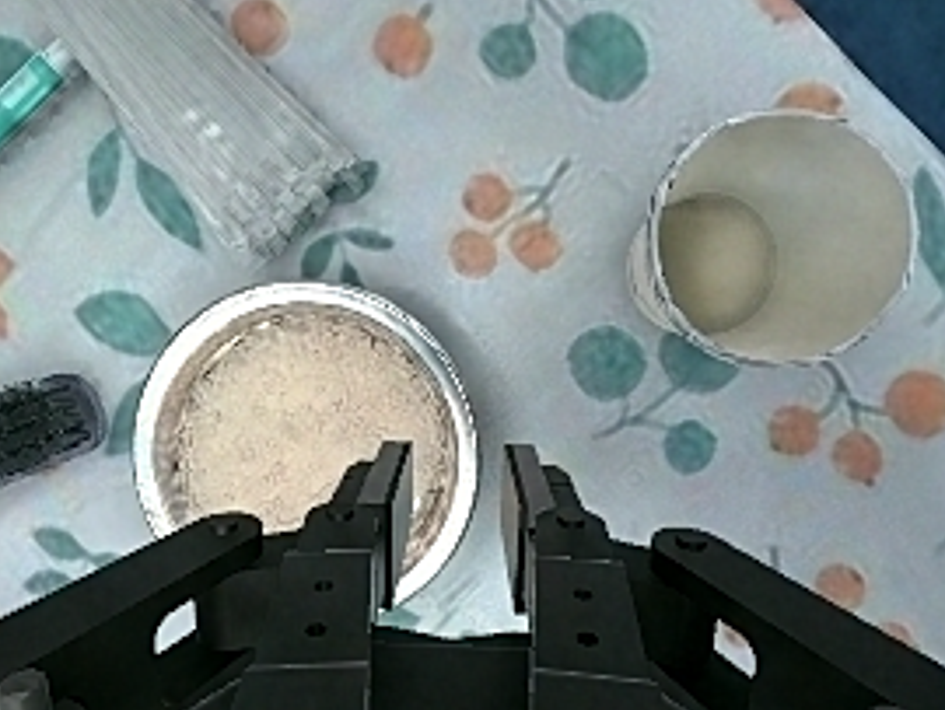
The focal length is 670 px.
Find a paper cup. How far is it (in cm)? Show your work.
Location: (768, 218)
Edge pixels: (651, 237), (916, 237)
Apparent size = 916 - 651 = 265 px
Physical size ~ 9.2 cm
Depth = focal length * physical size / apparent size = 670 * 9.2 / 265 = 23.3 cm
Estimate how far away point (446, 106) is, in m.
0.274
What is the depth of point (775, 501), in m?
0.278
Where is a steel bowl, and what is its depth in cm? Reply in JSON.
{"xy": [176, 393], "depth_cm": 26.1}
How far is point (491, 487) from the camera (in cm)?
28.7
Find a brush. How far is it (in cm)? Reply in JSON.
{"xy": [8, 445], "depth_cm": 27.2}
